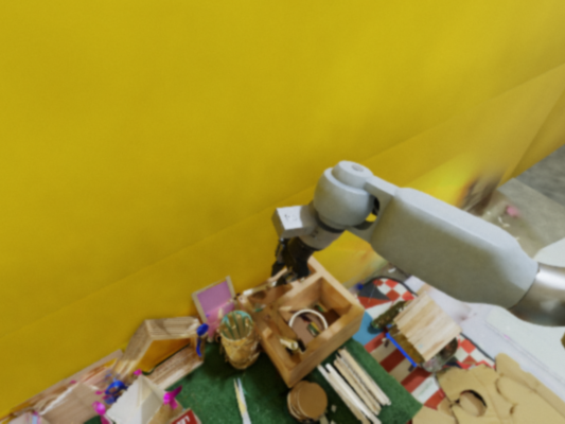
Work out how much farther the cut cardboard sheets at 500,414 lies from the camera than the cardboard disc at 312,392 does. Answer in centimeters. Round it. Close to 23 centimeters.
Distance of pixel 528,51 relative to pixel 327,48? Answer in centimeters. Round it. approx 74 centimeters
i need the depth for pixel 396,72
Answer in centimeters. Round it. Looks like 60 centimeters.
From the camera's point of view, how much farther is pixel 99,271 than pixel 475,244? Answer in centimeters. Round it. By about 8 centimeters.
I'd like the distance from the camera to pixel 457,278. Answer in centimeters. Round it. Roughly 41 centimeters from the viewpoint.
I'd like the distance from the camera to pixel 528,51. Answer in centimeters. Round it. Close to 87 centimeters.
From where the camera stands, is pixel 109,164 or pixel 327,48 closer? Pixel 109,164 is closer.
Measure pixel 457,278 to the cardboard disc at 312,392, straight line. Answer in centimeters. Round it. Looks like 39 centimeters.
